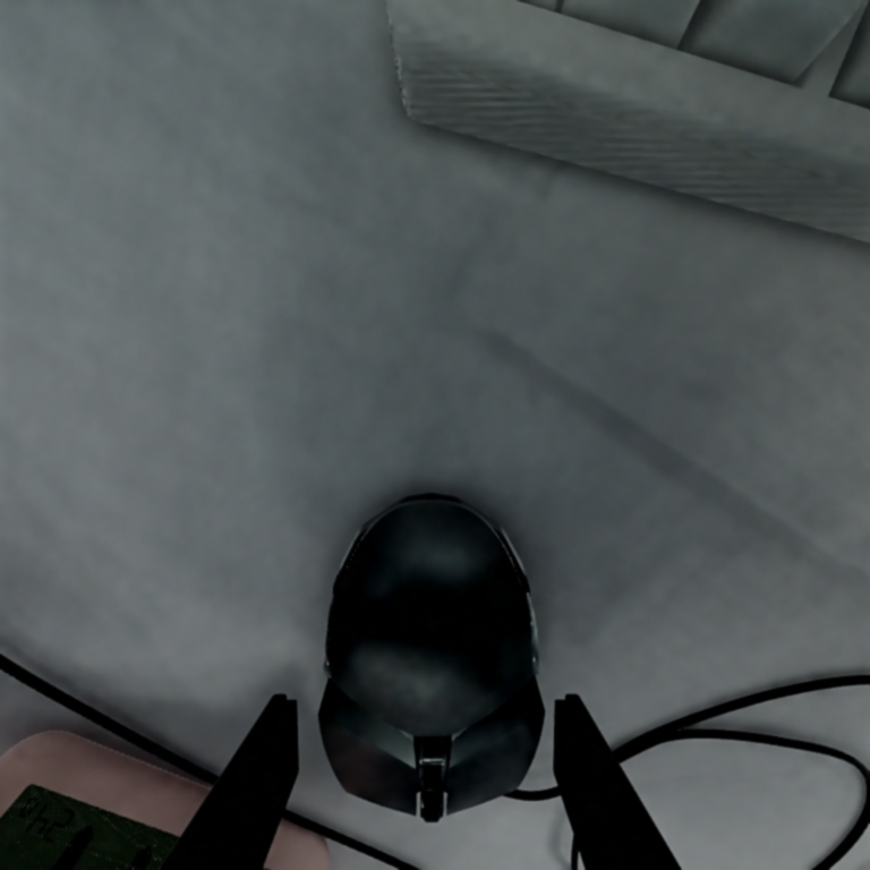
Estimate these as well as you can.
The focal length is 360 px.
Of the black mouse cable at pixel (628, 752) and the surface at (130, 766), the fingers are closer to the black mouse cable at pixel (628, 752).
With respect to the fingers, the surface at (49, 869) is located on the left.
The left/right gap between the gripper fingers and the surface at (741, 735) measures 12.1 centimetres right.
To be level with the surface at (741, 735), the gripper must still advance 3.4 centimetres.
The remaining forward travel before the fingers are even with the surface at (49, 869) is 0.8 centimetres.
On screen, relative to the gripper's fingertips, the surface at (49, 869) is lower.
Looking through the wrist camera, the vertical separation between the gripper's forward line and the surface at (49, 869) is 5.3 centimetres down.
